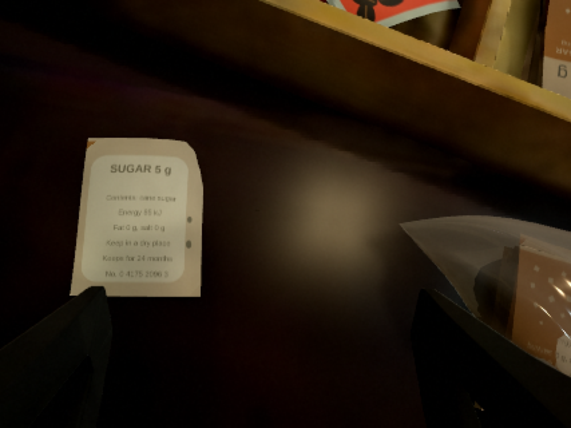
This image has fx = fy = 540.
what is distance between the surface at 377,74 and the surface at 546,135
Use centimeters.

About 7cm apart.

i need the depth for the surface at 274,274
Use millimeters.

217mm.

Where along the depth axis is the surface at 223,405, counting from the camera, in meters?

It's about 0.20m away.

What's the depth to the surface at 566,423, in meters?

That's 0.07m.

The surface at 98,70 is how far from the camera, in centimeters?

It's roughly 23cm from the lens.

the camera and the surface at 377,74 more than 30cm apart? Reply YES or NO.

NO

